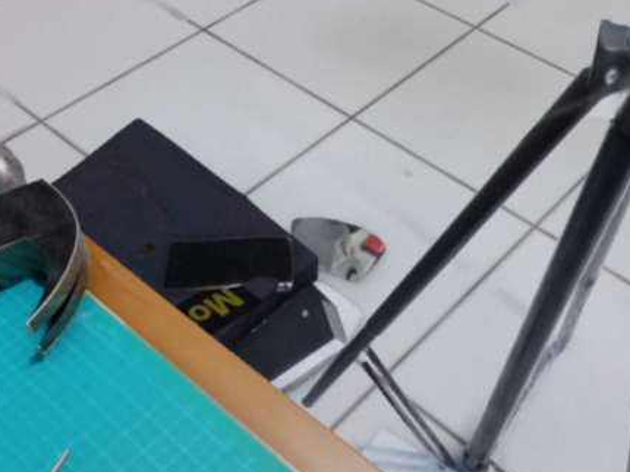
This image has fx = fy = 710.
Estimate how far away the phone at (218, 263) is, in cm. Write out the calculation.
Physical span: about 13.6 cm
Edges: (167, 263), (292, 263)
Apparent span = 292 - 167 = 125 px
Distance = focal length * physical span / apparent span = 710 * 13.6 / 125 = 77.2 cm
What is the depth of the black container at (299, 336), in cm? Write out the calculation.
Physical span: about 8.0 cm
Edges: (277, 309), (323, 364)
Apparent span = sqrt((323 - 277)^2 + (364 - 309)^2) = 72 px
Distance = focal length * physical span / apparent span = 710 * 8.0 / 72 = 78.9 cm
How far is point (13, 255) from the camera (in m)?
0.281
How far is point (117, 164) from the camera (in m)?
0.849
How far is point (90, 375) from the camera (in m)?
0.268
